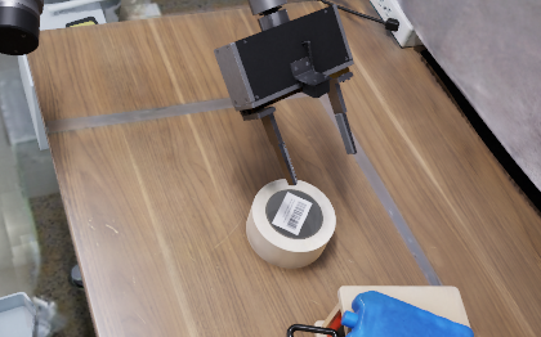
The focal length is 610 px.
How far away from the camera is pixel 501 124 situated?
0.99 meters

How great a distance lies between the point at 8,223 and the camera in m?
1.72

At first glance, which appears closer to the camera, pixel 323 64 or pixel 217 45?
pixel 323 64

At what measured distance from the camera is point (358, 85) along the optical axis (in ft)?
3.58

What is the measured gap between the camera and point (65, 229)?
5.747ft

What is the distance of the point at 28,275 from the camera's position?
5.388 feet

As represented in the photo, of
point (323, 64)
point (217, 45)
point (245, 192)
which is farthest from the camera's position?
point (217, 45)

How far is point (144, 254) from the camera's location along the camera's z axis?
2.640 ft

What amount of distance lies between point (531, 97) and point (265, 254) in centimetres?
45.9

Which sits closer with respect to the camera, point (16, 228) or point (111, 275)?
point (111, 275)

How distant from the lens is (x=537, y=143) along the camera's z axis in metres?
0.93

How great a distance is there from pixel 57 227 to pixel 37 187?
0.16 metres

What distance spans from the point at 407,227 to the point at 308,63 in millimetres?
329

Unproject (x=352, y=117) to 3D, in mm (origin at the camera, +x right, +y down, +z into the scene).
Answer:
(136, -85, 1041)

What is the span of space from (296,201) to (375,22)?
51.3 cm

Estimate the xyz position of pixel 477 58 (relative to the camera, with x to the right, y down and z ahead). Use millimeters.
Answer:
(328, -175, 1010)

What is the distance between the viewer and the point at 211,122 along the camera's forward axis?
96.9cm

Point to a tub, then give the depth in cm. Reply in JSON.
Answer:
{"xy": [9, 329], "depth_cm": 153.9}
